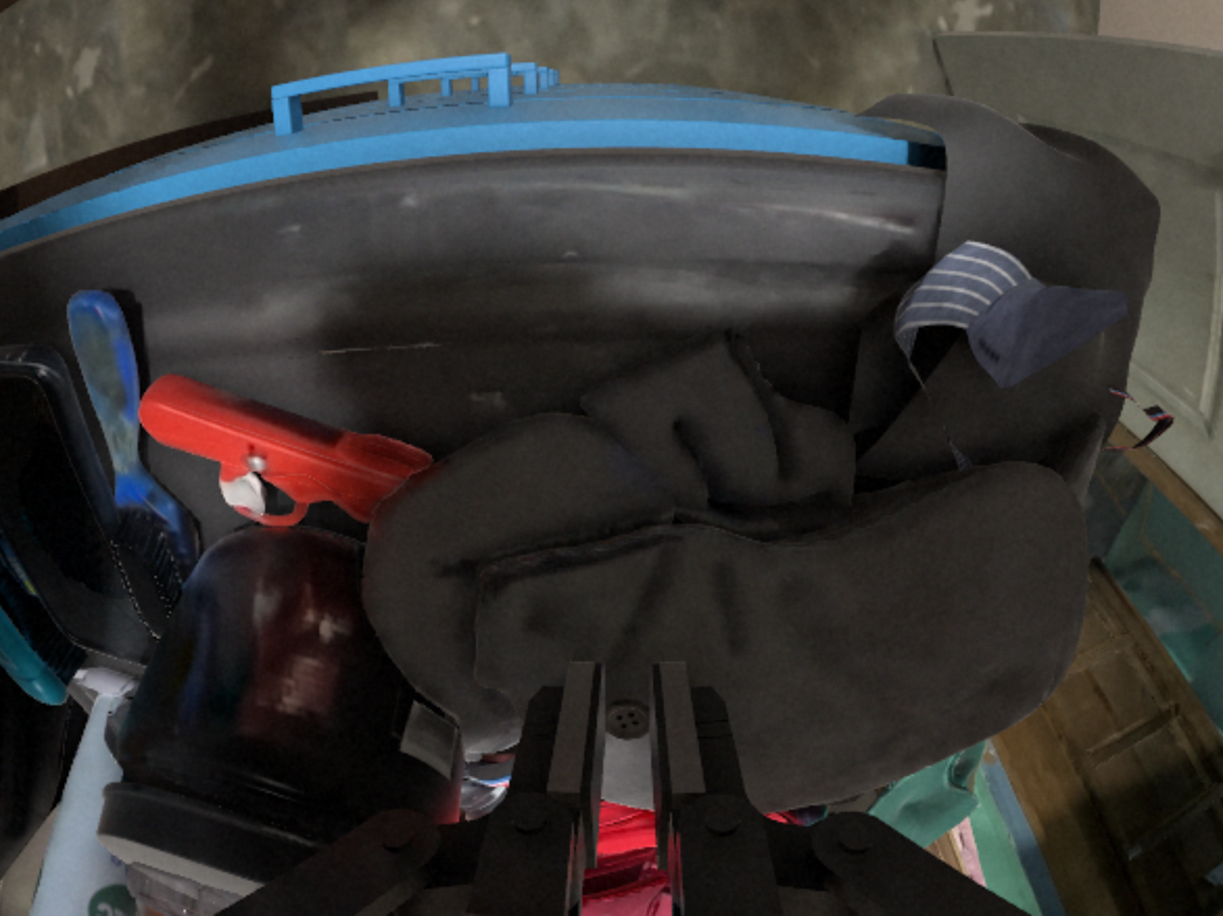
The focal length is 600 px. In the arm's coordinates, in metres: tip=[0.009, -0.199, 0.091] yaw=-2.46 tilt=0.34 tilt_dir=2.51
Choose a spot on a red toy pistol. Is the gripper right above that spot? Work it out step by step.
Red toy pistol: at (284, 439)
Where the gripper would land: (611, 556)
Error right in the picture ≈ -0.092 m
Error up in the picture ≈ 0.022 m
Picture right, in the arm's axes = (cos(yaw), sin(yaw)) = (cos(-2.46), sin(-2.46)) = (-0.777, -0.630)
Picture up, in the arm's axes = (-sin(yaw), cos(yaw)) = (0.630, -0.777)
Move = error right × picture right + error up × picture up = -0.092 × (-0.777, -0.630) + 0.022 × (0.630, -0.777) = (0.085, 0.041) m
Target = tip + move = (0.009, -0.199) + (0.085, 0.041) = (0.094, -0.158) m
Distance to move = √(0.085² + 0.041²) = 0.094 m
Lined up (within 0.02 m)? 0.094 ≥ 0.02, so no
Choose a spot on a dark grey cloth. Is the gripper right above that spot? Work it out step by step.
Dark grey cloth: at (524, 583)
Where the gripper would land: (611, 556)
Error right in the picture ≈ -0.022 m
Error up in the picture ≈ -0.003 m
Picture right, in the arm's axes = (cos(yaw), sin(yaw)) = (cos(-2.46), sin(-2.46)) = (-0.777, -0.630)
Picture up, in the arm's axes = (-sin(yaw), cos(yaw)) = (0.630, -0.777)
Move = error right × picture right + error up × picture up = -0.022 × (-0.777, -0.630) + (-0.003) × (0.630, -0.777) = (0.015, 0.016) m
Target = tip + move = (0.009, -0.199) + (0.015, 0.016) = (0.024, -0.183) m
Distance to move = √(0.015² + 0.016²) = 0.022 m
Lined up (within 0.02 m)? 0.022 ≥ 0.02, so no
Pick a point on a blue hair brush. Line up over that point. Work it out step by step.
Blue hair brush: at (155, 541)
Where the gripper would land: (611, 556)
Error right in the picture ≈ -0.164 m
Error up in the picture ≈ -0.018 m (measured in the arm's xy plane; from this camera angle, the point appears above the landing spot)
Picture right, in the arm's axes = (cos(yaw), sin(yaw)) = (cos(-2.46), sin(-2.46)) = (-0.777, -0.630)
Picture up, in the arm's axes = (-sin(yaw), cos(yaw)) = (0.630, -0.777)
Move = error right × picture right + error up × picture up = -0.164 × (-0.777, -0.630) + (-0.018) × (0.630, -0.777) = (0.116, 0.117) m
Target = tip + move = (0.009, -0.199) + (0.116, 0.117) = (0.125, -0.082) m
Distance to move = √(0.116² + 0.117²) = 0.165 m
Already lined up (within 0.02 m)? 0.165 ≥ 0.02, so no
